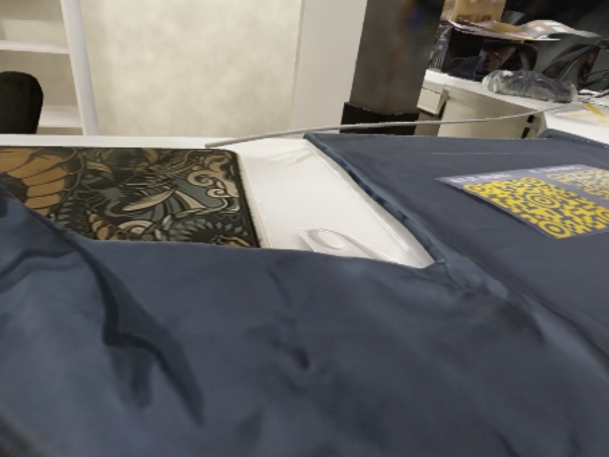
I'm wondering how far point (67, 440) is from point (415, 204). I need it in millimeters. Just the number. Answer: 277
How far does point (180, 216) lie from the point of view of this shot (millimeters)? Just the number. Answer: 266
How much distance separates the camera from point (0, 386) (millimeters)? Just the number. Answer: 126
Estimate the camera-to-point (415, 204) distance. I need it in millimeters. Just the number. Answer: 315
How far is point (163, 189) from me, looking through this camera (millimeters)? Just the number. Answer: 301
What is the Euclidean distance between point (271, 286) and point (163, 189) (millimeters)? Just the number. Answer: 158
